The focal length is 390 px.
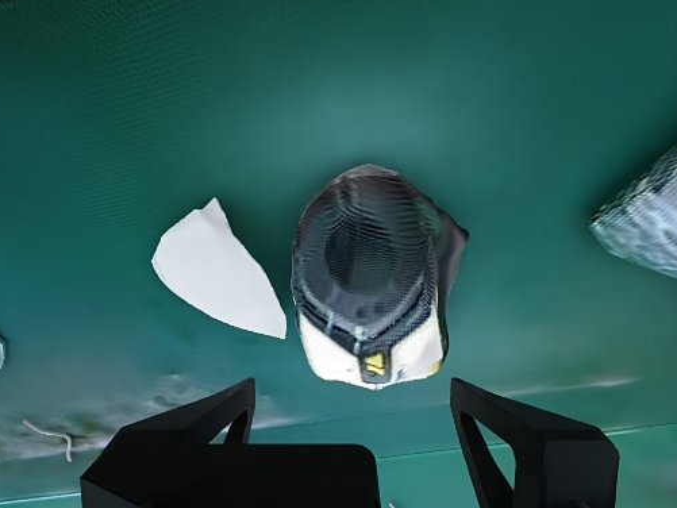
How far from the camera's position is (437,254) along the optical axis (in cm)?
16.6

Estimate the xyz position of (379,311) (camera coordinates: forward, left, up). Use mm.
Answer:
(152, -16, -20)

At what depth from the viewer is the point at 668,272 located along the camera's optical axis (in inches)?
6.41

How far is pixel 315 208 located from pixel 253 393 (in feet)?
0.294

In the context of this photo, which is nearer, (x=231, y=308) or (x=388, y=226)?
(x=388, y=226)

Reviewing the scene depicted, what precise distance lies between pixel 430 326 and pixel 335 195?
0.211ft

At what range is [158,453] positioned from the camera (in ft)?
0.349

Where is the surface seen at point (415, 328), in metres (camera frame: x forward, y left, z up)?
(0.157, -0.030, -0.027)

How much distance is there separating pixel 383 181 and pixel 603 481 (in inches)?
4.33

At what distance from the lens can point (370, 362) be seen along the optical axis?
0.169m

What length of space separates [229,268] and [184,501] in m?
0.080

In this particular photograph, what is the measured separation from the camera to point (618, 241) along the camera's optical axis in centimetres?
16.0

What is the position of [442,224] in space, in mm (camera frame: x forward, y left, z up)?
(160, -43, 13)

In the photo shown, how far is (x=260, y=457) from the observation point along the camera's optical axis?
105 mm

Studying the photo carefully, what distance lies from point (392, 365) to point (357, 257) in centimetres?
5.5

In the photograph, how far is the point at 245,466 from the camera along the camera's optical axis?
10.4 centimetres

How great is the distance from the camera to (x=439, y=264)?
0.171 meters

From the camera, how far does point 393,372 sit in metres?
0.182
